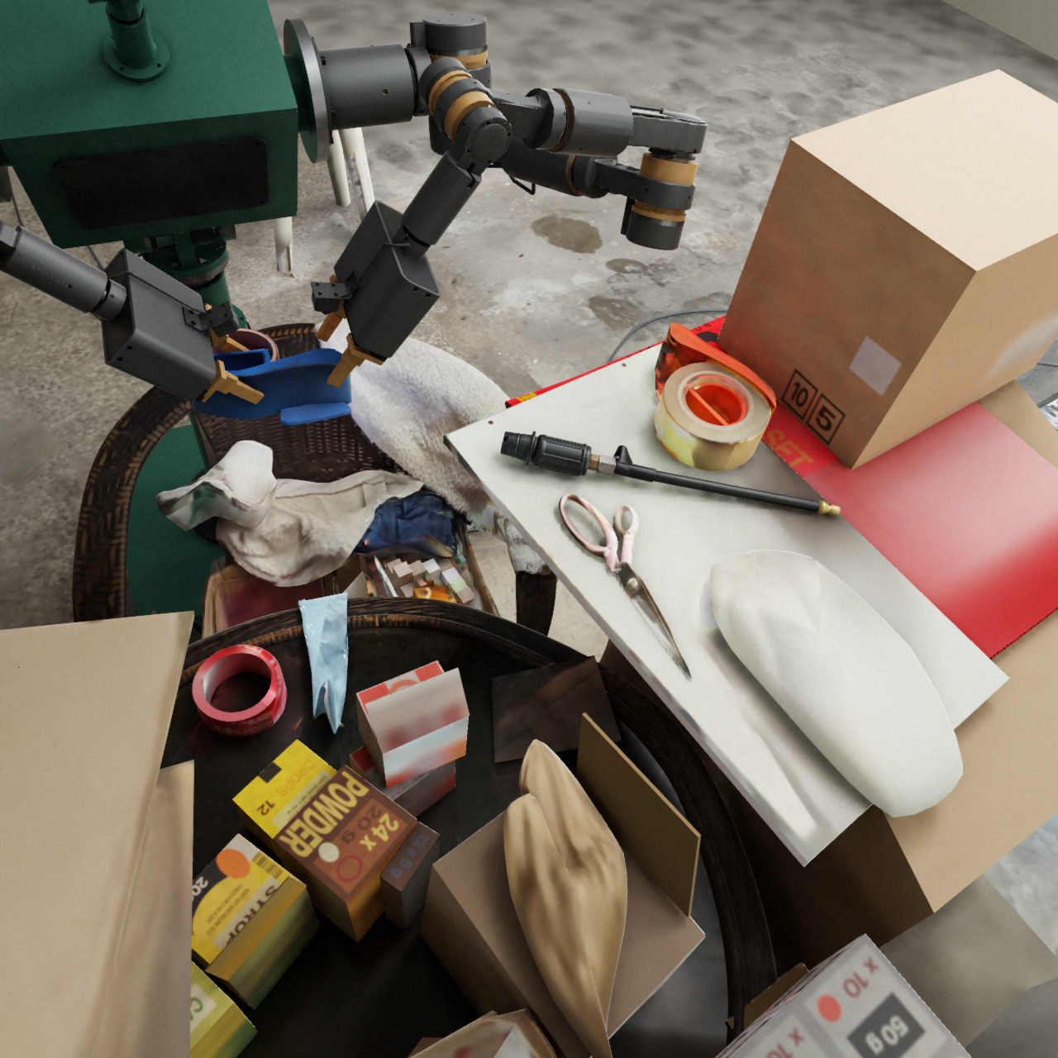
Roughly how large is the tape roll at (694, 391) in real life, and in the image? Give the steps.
True size ≈ 13.9 cm
Edges: (670, 453), (732, 357)
Apparent size = √((732 − 670)² + (453 − 357)²) = 114 px
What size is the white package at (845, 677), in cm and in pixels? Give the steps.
True size ≈ 28.7 cm
Edges: (737, 553), (948, 794)
Apparent size = √((948 − 737)² + (794 − 553)²) = 320 px
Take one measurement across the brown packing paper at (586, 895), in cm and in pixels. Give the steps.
True size ≈ 8.9 cm
Edges: (515, 906), (627, 890)
Apparent size = √((627 − 515)² + (906 − 890)²) = 113 px
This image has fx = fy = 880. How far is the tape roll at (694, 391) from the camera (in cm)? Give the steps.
Depth = focal length × true size / apparent size = 880 × 13.9 / 114 = 107.3 cm
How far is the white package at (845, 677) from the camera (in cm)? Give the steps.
Depth = focal length × true size / apparent size = 880 × 28.7 / 320 = 78.9 cm
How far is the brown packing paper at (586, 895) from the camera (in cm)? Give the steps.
Depth = focal length × true size / apparent size = 880 × 8.9 / 113 = 69.3 cm
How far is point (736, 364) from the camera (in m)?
1.027
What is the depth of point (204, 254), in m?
1.330
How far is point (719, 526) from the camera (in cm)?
95.9
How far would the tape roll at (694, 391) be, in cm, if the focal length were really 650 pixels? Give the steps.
Depth = focal length × true size / apparent size = 650 × 13.9 / 114 = 79.3 cm
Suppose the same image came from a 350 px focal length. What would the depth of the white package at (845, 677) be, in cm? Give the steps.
Depth = focal length × true size / apparent size = 350 × 28.7 / 320 = 31.4 cm
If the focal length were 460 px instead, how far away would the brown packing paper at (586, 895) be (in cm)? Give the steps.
Depth = focal length × true size / apparent size = 460 × 8.9 / 113 = 36.2 cm
